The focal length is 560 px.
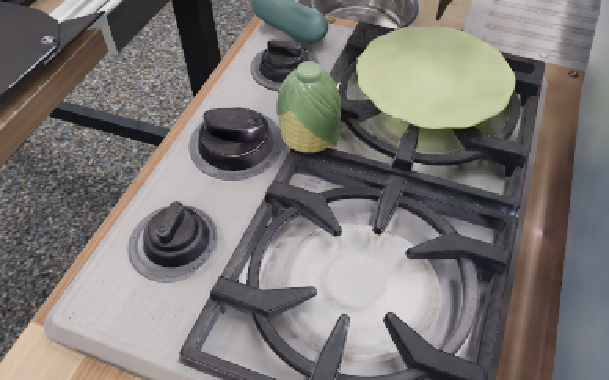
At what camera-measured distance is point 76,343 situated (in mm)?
274

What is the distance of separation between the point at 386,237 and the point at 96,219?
2.652 feet

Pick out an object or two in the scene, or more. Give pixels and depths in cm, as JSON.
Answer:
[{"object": "yellow-green plate", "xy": [413, 88], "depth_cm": 34.6}, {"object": "green cucumber", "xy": [281, 11], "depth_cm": 40.9}, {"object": "knob", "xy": [231, 129], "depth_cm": 32.9}, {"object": "corncob", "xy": [319, 93], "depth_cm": 30.0}]

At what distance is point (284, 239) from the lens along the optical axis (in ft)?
1.01

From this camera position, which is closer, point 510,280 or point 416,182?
point 510,280

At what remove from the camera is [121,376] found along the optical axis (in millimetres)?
272

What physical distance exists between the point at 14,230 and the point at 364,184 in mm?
856

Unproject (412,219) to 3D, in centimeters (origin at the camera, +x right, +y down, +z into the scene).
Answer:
(6.1, 1.6, 31.4)

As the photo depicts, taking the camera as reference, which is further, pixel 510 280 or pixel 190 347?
pixel 510 280

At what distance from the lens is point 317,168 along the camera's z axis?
0.33 meters

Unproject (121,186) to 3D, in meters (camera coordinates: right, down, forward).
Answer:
(-0.340, -0.007, 1.038)

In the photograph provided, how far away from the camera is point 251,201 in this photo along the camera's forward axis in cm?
32.3

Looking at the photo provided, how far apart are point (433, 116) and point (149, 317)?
192 mm

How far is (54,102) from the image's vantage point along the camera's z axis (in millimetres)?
428

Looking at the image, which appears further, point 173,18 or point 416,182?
point 173,18

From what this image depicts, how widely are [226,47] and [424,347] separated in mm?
1145

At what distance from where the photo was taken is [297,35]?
0.40 metres

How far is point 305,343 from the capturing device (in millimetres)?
268
